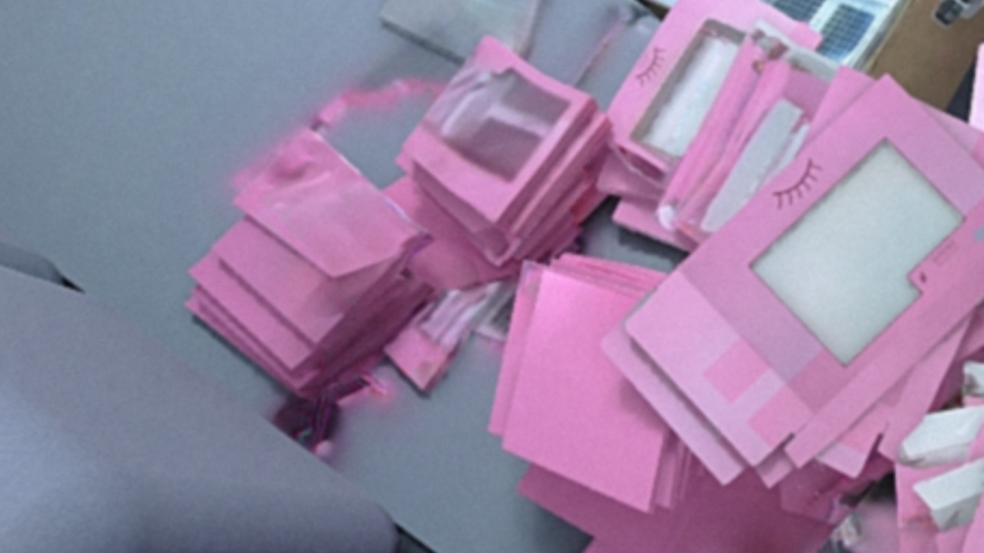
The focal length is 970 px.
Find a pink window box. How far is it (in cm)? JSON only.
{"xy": [784, 284], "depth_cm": 79.0}
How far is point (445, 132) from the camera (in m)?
1.05
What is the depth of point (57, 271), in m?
1.27
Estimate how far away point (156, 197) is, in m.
1.32
